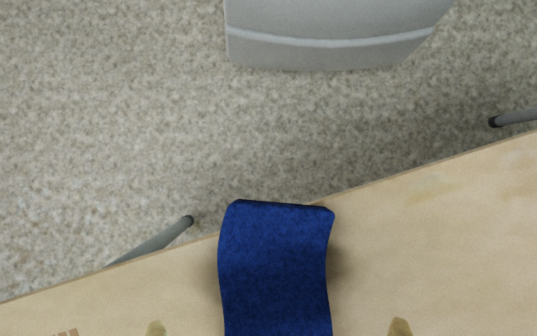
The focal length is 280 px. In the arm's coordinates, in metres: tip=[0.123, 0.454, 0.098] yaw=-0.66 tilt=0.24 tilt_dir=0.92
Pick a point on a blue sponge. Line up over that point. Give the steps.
Blue sponge: at (269, 275)
Where the gripper would land: (275, 293)
Gap right in the picture ≈ -0.004 m
Gap up in the picture ≈ 0.011 m
Picture right, in the arm's axes = (cos(yaw), sin(yaw)) = (cos(-0.66), sin(-0.66)) = (0.790, -0.613)
Picture up, in the arm's axes = (-sin(yaw), cos(yaw)) = (0.613, 0.790)
Move = gap right × picture right + gap up × picture up = -0.004 × (0.790, -0.613) + 0.011 × (0.613, 0.790) = (0.004, 0.011) m
Target = tip + move = (0.123, 0.454) + (0.004, 0.011) = (0.127, 0.465) m
Length of the move = √(0.004² + 0.011²) = 0.012 m
Lined up to begin with (within 0.02 m)? 0.012 < 0.02, so yes
